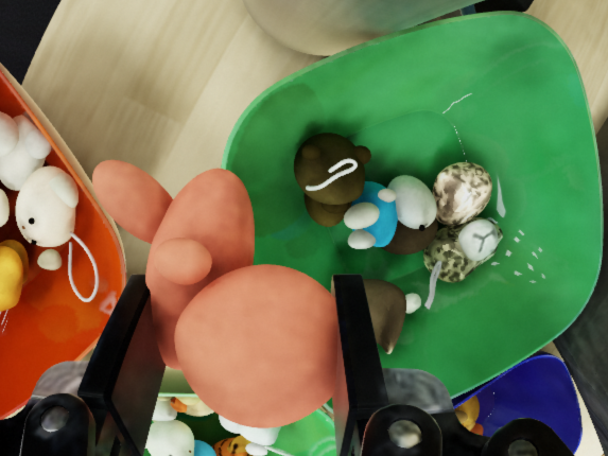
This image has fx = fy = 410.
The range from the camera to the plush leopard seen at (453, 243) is 243 millimeters.
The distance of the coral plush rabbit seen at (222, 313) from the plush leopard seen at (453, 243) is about 204 millimeters.
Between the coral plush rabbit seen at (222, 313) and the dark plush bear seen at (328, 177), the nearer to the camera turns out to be the coral plush rabbit.
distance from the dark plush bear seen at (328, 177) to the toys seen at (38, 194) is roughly 152 millimeters
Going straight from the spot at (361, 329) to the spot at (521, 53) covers 193 millimeters.
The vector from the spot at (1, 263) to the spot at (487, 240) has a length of 293 millimeters.
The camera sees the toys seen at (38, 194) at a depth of 181 millimeters.
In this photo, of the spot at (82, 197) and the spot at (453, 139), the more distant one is the spot at (453, 139).
